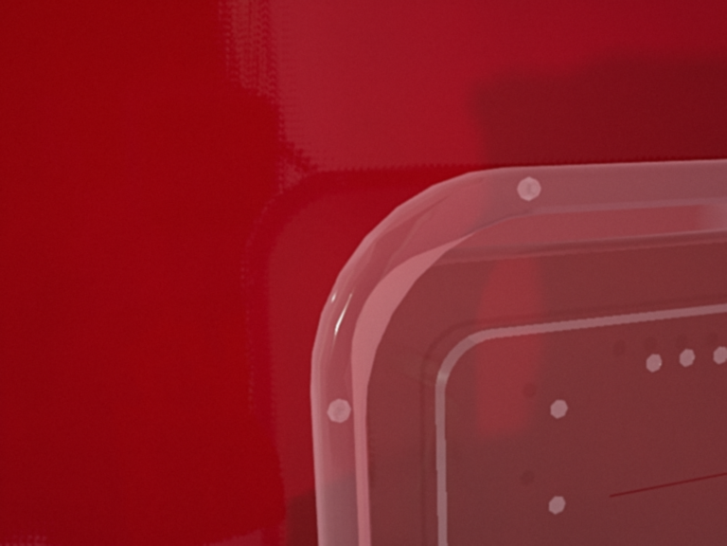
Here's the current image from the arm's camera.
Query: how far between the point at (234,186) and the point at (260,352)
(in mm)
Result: 26mm
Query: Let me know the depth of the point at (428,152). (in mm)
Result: 101mm
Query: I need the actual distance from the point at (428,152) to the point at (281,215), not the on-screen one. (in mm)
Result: 26mm
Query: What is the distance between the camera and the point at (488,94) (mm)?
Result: 102mm
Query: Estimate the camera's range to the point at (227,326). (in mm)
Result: 96mm
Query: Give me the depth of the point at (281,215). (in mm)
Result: 96mm
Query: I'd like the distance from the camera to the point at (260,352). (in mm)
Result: 98mm
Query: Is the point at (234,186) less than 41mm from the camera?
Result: No
